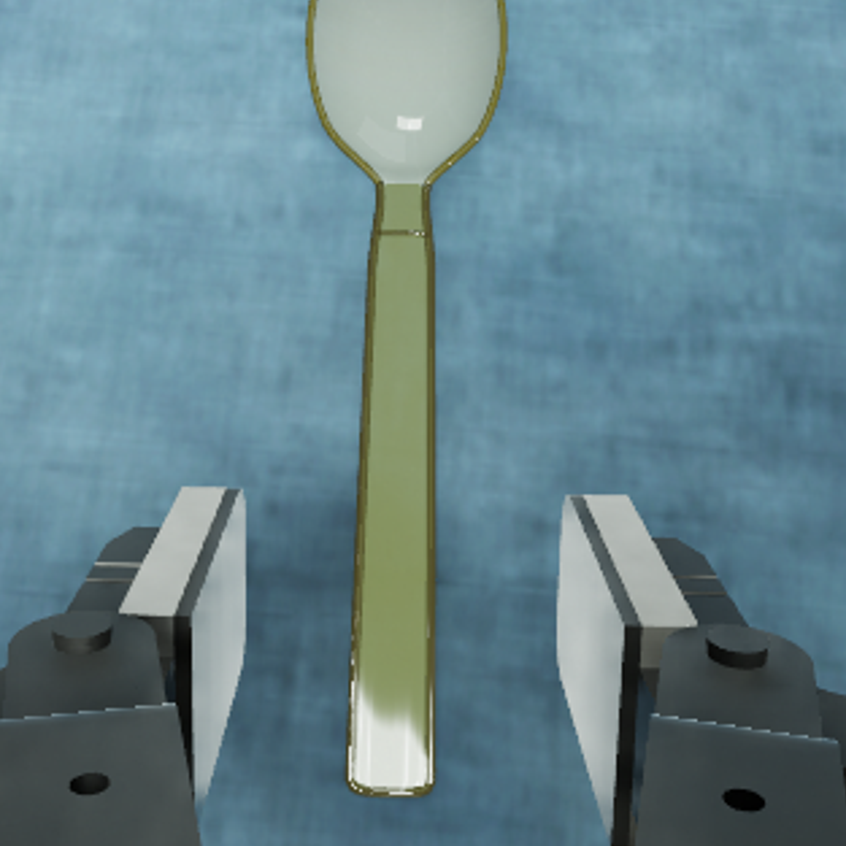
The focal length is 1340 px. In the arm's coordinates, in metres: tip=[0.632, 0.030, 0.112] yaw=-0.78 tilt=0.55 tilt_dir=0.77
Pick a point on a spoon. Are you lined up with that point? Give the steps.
Spoon: at (428, 87)
Spot straight below the gripper: (396, 623)
Gap right in the image ~ 0.005 m
Gap up in the image ~ 0.085 m
Image right, in the arm's axes = (cos(yaw), sin(yaw)) = (cos(-0.78), sin(-0.78)) = (0.711, -0.703)
Image up, in the arm's axes = (-sin(yaw), cos(yaw)) = (0.703, 0.711)
Move = gap right * image right + gap up * image up = 0.005 * (0.711, -0.703) + 0.085 * (0.703, 0.711) = (0.063, 0.057) m
Target = tip + move = (0.632, 0.030) + (0.063, 0.057) = (0.695, 0.087) m
Length of the move = sqrt(0.063**2 + 0.057**2) = 0.085 m
Lined up (within 0.02 m)? 0.085 >= 0.02, so no
